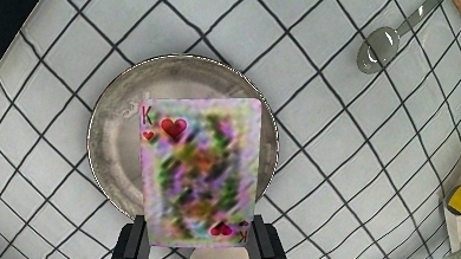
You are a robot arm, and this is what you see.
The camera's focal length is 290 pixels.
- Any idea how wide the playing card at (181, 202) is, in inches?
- 2.2 inches
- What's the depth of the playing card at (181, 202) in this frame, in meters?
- 0.139 meters
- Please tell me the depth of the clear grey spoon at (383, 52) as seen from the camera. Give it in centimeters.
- 18.8 centimeters
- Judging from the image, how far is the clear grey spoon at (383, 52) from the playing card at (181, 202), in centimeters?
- 18.7 centimeters
